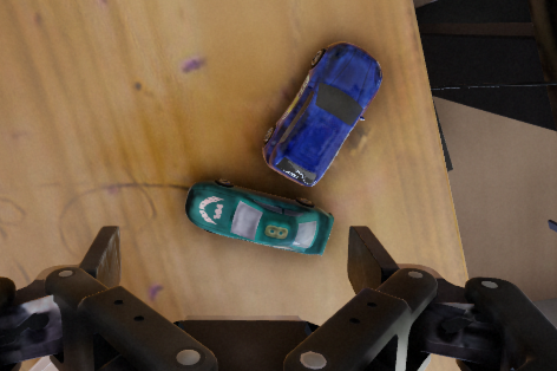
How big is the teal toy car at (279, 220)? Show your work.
Real size ~ 7.1 cm
Edges: (186, 198), (330, 233)
Apparent size = sqrt((330 - 186)**2 + (233 - 198)**2) = 148 px
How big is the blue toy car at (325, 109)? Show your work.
Real size ~ 6.6 cm
Edges: (284, 175), (363, 49)
Apparent size = sqrt((363 - 284)**2 + (175 - 49)**2) = 149 px
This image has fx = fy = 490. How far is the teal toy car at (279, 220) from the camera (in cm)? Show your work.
Depth = focal length * real size / apparent size = 490 * 7.1 / 148 = 23.5 cm
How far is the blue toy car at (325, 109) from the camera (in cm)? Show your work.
Depth = focal length * real size / apparent size = 490 * 6.6 / 149 = 21.7 cm
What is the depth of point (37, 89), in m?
0.226
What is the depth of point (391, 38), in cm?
22.9
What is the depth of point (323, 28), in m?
0.227
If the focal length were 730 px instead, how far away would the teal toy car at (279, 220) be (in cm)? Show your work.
Depth = focal length * real size / apparent size = 730 * 7.1 / 148 = 35.0 cm
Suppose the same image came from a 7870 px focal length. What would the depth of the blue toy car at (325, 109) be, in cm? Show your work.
Depth = focal length * real size / apparent size = 7870 * 6.6 / 149 = 348.6 cm
